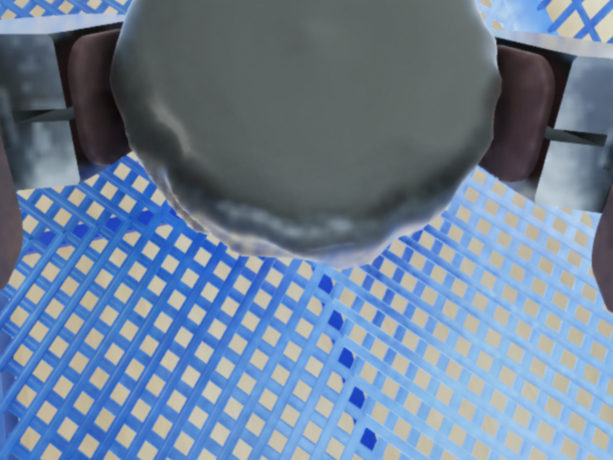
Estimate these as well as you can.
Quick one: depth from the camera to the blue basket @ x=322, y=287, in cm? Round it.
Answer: 16 cm
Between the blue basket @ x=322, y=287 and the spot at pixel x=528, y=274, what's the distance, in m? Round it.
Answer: 0.07 m
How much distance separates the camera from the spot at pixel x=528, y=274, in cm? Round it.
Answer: 17 cm
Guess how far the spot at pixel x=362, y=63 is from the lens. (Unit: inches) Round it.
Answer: 4 in
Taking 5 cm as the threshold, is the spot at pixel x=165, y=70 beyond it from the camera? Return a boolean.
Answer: true
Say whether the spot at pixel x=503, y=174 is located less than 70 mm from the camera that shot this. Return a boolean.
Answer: false
